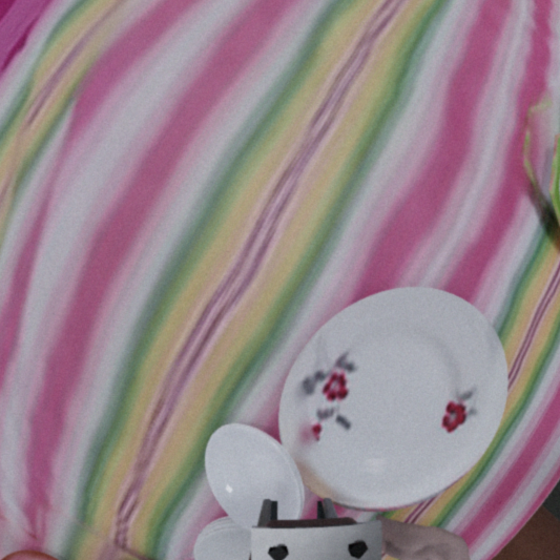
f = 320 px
**Question:** What's the distance from my viewpoint to pixel (394, 304)?
**Answer:** 7.0 inches

**Question:** Which is the far one, pixel (294, 492) or pixel (364, 373)?
**Answer:** pixel (364, 373)

**Question:** At what distance from the camera does pixel (458, 391) appear?
**Answer:** 7.4 inches

**Question:** how far away is pixel (557, 178) from the camera in this shot
**Answer:** 7.3 inches

**Question:** What's the distance from my viewpoint to pixel (271, 453)?
**Answer:** 7.0 inches

